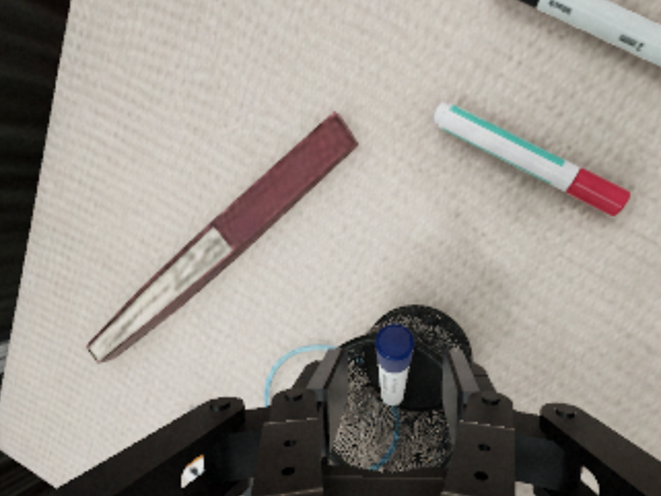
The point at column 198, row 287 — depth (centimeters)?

The camera is 37.7 centimeters from the point at column 198, row 287.

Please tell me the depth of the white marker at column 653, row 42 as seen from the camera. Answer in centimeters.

It's roughly 21.6 centimeters from the lens.

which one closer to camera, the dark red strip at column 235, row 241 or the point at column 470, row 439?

The point at column 470, row 439 is nearer.

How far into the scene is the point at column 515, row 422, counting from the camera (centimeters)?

The point at column 515, row 422 sits about 9.7 centimeters away.

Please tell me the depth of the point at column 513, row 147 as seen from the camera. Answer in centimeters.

25.1 centimeters, roughly.

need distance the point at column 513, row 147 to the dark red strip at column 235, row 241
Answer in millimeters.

About 224 millimeters apart.

